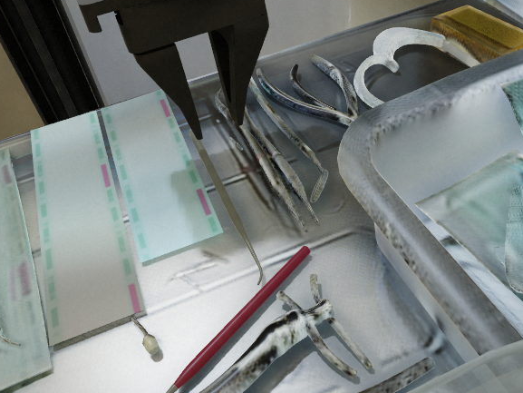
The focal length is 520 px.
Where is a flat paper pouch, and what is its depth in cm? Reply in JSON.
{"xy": [157, 153], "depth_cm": 35.2}
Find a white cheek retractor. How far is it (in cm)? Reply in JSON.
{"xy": [393, 38], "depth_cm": 40.0}
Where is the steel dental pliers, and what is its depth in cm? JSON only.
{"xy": [301, 106], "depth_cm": 36.4}
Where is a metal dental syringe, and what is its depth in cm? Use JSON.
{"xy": [276, 346], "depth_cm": 23.5}
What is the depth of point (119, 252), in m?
0.296
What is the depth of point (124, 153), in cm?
35.5
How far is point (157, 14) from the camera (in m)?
0.240
